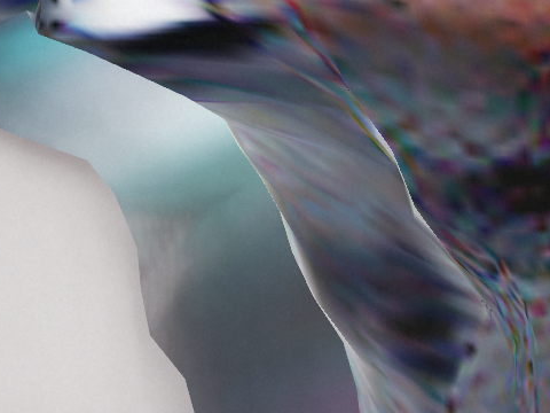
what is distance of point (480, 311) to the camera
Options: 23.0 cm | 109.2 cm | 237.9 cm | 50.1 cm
50.1 cm
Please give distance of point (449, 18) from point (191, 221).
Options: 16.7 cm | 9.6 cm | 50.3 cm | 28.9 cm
9.6 cm
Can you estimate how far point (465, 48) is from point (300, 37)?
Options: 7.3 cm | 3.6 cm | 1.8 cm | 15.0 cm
3.6 cm
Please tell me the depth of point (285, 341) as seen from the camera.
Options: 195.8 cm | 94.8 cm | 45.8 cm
45.8 cm
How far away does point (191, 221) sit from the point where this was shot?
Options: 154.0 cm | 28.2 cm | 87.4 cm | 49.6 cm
49.6 cm
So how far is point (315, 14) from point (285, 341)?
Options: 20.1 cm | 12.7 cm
12.7 cm
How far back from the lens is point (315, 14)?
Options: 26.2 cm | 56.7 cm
56.7 cm
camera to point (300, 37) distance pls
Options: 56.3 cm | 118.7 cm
56.3 cm
